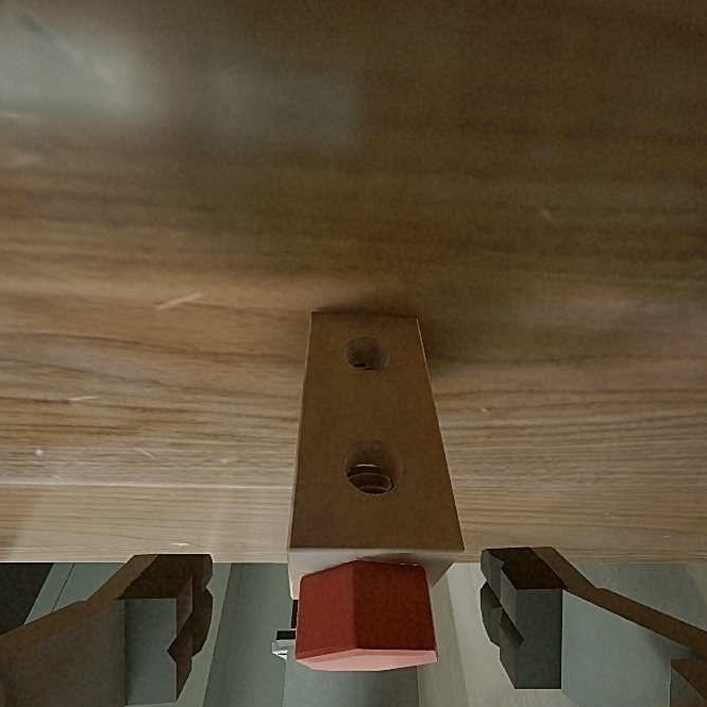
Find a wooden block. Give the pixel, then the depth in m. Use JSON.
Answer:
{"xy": [359, 431], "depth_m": 0.078}

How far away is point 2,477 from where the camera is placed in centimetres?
16.8

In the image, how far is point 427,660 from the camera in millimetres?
63

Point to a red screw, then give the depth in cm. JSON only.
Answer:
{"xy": [358, 630], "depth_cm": 5.6}

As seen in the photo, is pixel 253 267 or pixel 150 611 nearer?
pixel 150 611

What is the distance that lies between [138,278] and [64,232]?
1.7 centimetres

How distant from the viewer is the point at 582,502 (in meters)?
0.193

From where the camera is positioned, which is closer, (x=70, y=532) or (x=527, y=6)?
(x=527, y=6)

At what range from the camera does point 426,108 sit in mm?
71

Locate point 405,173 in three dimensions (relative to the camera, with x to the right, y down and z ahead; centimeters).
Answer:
(1.1, -3.7, 7.9)

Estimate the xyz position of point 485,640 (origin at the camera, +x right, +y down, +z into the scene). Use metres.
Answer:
(0.402, 0.867, 1.136)

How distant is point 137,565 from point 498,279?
101 mm

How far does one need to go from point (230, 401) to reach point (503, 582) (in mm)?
97

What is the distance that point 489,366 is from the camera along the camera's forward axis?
0.120m

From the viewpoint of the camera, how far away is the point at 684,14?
6.2cm

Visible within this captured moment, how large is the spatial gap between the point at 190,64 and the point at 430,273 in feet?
0.207

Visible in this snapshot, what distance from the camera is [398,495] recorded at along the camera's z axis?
0.068m

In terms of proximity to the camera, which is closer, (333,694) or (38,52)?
(38,52)

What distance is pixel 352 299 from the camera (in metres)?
0.102
